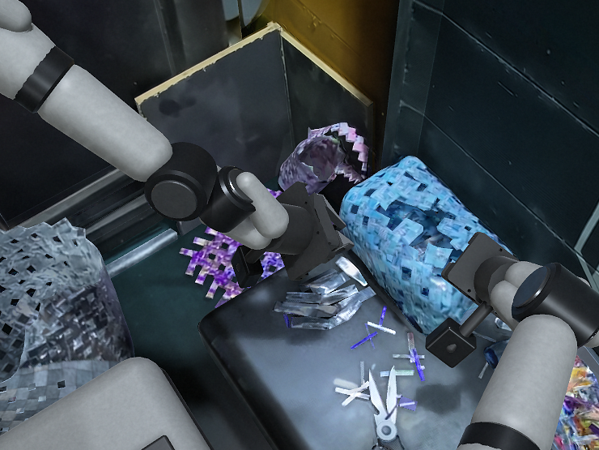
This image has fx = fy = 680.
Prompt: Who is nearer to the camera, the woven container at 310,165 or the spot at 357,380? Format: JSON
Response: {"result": "spot at 357,380"}

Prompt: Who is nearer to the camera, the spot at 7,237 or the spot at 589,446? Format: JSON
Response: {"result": "spot at 589,446"}

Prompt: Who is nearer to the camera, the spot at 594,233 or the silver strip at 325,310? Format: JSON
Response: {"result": "spot at 594,233"}

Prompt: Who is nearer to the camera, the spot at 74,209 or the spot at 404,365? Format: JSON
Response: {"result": "spot at 404,365"}

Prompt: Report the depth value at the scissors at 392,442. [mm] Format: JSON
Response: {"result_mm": 839}

